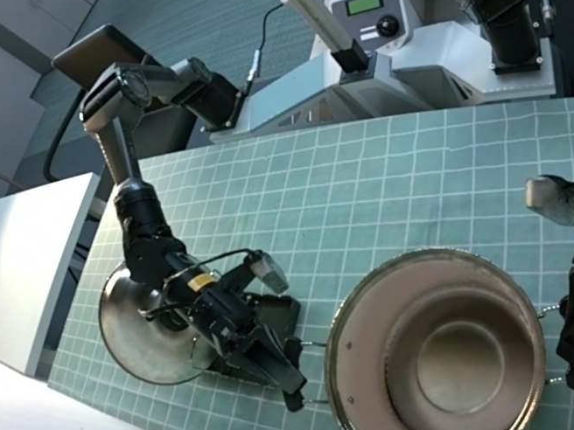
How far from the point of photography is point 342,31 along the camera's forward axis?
2.572 ft

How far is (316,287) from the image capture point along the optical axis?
2.353 ft

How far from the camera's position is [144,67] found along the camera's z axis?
768 mm

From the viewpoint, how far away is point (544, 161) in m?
0.595

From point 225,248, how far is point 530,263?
0.518 m

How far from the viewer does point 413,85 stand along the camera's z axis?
0.914 meters

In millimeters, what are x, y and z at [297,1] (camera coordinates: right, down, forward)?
(20, -340, 727)

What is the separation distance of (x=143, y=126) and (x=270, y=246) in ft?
4.331

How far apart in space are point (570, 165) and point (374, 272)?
0.319 m

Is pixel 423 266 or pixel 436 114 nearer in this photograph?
pixel 423 266

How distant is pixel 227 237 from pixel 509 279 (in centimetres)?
55.8

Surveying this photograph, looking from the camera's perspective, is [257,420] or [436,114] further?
[436,114]

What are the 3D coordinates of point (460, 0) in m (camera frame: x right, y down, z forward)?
(0.235, -0.291, 0.590)

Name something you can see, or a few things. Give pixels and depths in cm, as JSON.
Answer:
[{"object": "office chair", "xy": [88, 62], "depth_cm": 169.8}, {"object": "pot", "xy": [438, 343], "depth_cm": 55.4}]

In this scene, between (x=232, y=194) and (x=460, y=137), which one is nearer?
(x=460, y=137)

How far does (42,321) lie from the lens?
1.170 metres

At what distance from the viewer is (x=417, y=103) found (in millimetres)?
948

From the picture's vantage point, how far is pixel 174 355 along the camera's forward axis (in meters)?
0.674
